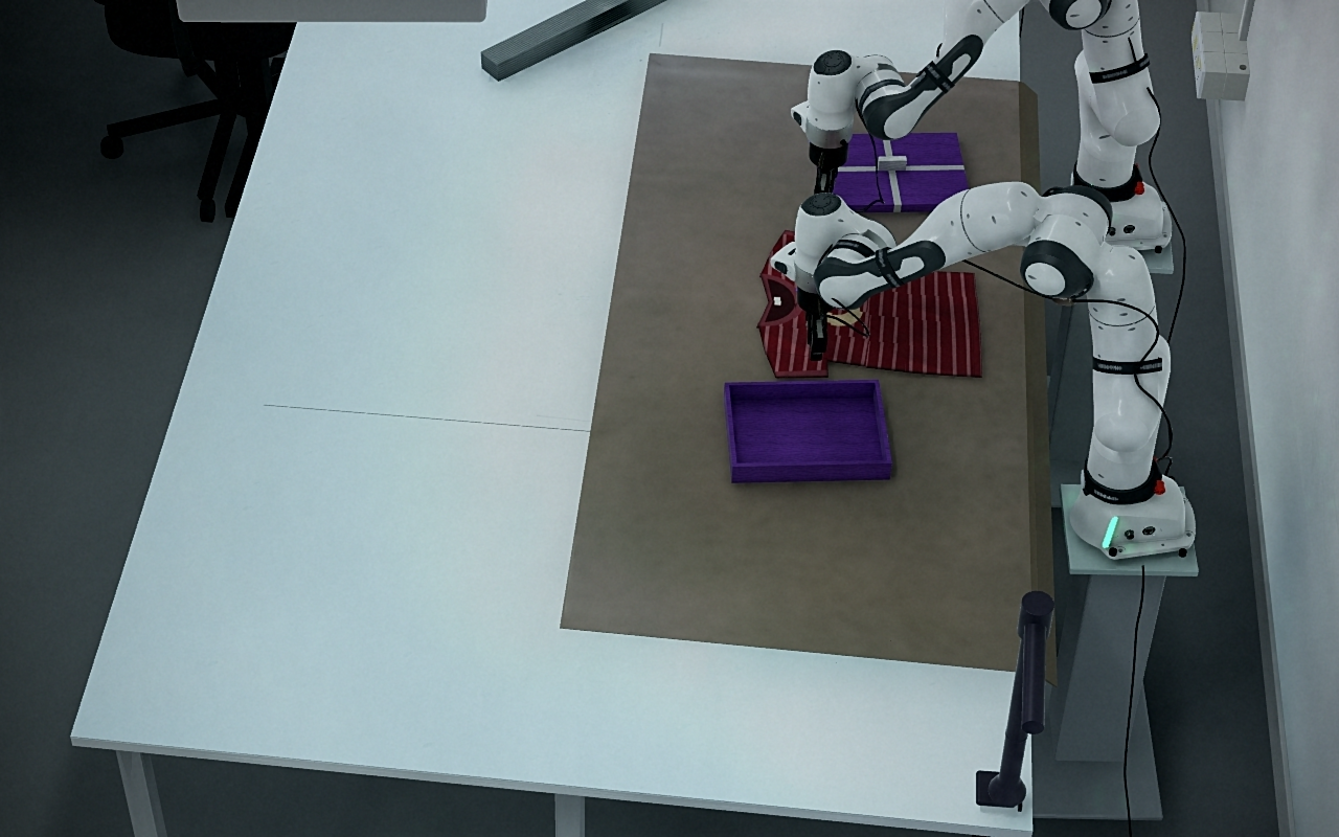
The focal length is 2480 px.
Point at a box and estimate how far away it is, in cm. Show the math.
Position in the image: (820, 411)
Edge pixels: (727, 432), (886, 429)
Size in pixels = √((886 − 727)² + (432 − 429)²) = 159 px
True size ≈ 28.8 cm
Distance from the camera = focal length × true size / size in pixels = 2480 × 28.8 / 159 = 449.2 cm
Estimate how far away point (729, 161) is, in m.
5.044
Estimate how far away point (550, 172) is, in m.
5.009
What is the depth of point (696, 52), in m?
5.298
